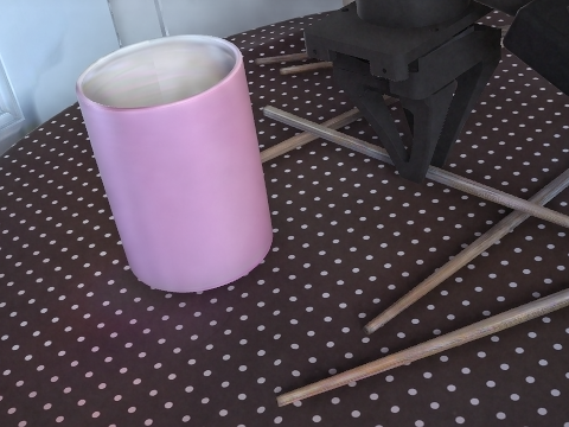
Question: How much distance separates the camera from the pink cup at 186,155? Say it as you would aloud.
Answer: Three hundred eighty millimetres.

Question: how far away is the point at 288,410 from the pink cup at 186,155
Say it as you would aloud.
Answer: One hundred twenty-five millimetres.

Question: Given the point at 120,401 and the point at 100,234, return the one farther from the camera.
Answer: The point at 100,234.

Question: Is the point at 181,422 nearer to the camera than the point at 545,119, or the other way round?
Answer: The point at 181,422.

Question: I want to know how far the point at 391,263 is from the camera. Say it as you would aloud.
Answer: Four hundred twenty-two millimetres.

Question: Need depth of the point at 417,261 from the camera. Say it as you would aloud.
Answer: Four hundred twenty-one millimetres.

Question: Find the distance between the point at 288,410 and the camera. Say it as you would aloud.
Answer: Three hundred forty-eight millimetres.

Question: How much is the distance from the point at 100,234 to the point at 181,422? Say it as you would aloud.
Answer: One hundred sixty-three millimetres.

